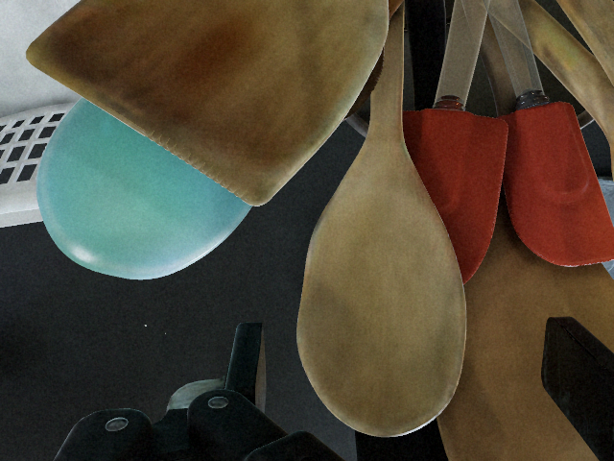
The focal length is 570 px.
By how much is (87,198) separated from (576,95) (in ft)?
0.62

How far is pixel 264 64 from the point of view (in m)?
0.13

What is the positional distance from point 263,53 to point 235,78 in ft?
0.04

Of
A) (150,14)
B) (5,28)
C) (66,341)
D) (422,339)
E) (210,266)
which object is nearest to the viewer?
(150,14)

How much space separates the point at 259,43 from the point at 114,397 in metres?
0.58

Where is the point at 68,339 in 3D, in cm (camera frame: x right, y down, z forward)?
(-23.8, 10.9, 57.1)

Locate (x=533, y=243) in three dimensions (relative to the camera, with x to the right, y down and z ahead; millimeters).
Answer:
(87, 5, 219)

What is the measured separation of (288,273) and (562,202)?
319mm

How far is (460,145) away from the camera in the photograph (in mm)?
225

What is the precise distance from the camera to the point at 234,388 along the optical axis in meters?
0.12

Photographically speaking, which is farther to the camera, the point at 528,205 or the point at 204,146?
the point at 528,205

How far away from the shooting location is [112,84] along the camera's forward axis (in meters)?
0.11

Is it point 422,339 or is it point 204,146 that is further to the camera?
point 422,339

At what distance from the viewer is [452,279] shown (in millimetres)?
200

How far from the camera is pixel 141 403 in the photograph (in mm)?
640

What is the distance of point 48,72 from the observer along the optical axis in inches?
4.33

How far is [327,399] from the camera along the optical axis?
0.622 feet

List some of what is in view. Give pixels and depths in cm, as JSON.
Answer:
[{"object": "wooden spoon", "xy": [359, 290], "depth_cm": 20.9}, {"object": "small red spatula", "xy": [560, 184], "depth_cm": 22.2}]
